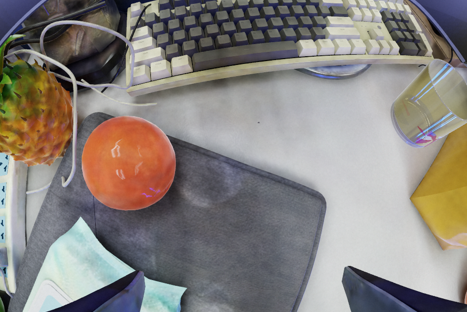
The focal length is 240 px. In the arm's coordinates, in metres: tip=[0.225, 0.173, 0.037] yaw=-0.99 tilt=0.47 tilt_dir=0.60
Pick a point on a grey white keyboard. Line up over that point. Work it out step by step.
Grey white keyboard: at (202, 28)
Spot straight below the gripper: (238, 258)
Error right in the picture ≈ -0.040 m
Error up in the picture ≈ 0.245 m
Picture right, in the arm's axes = (cos(yaw), sin(yaw)) = (cos(-0.99), sin(-0.99)) = (0.549, -0.836)
Picture up, in the arm's axes = (-sin(yaw), cos(yaw)) = (0.836, 0.549)
Move = error right × picture right + error up × picture up = -0.040 × (0.549, -0.836) + 0.245 × (0.836, 0.549) = (0.183, 0.168) m
Target = tip + move = (0.225, 0.173) + (0.183, 0.168) = (0.408, 0.341) m
Length of the move = √(0.183² + 0.168²) = 0.248 m
Lined up already (within 0.02 m)? 0.248 ≥ 0.02, so no
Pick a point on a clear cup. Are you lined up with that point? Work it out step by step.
Clear cup: at (431, 118)
Spot straight below the gripper: (238, 258)
Error right in the picture ≈ 0.207 m
Error up in the picture ≈ 0.122 m
Picture right, in the arm's axes = (cos(yaw), sin(yaw)) = (cos(-0.99), sin(-0.99)) = (0.549, -0.836)
Picture up, in the arm's axes = (-sin(yaw), cos(yaw)) = (0.836, 0.549)
Move = error right × picture right + error up × picture up = 0.207 × (0.549, -0.836) + 0.122 × (0.836, 0.549) = (0.216, -0.106) m
Target = tip + move = (0.225, 0.173) + (0.216, -0.106) = (0.441, 0.067) m
Length of the move = √(0.216² + (-0.106)²) = 0.241 m
Lined up (within 0.02 m)? 0.241 ≥ 0.02, so no
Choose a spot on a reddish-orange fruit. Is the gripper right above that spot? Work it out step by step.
Reddish-orange fruit: at (128, 162)
Spot straight below the gripper: (238, 258)
Error right in the picture ≈ -0.074 m
Error up in the picture ≈ 0.065 m
Picture right, in the arm's axes = (cos(yaw), sin(yaw)) = (cos(-0.99), sin(-0.99)) = (0.549, -0.836)
Picture up, in the arm's axes = (-sin(yaw), cos(yaw)) = (0.836, 0.549)
Move = error right × picture right + error up × picture up = -0.074 × (0.549, -0.836) + 0.065 × (0.836, 0.549) = (0.014, 0.098) m
Target = tip + move = (0.225, 0.173) + (0.014, 0.098) = (0.239, 0.271) m
Length of the move = √(0.014² + 0.098²) = 0.099 m
Lined up (within 0.02 m)? 0.099 ≥ 0.02, so no
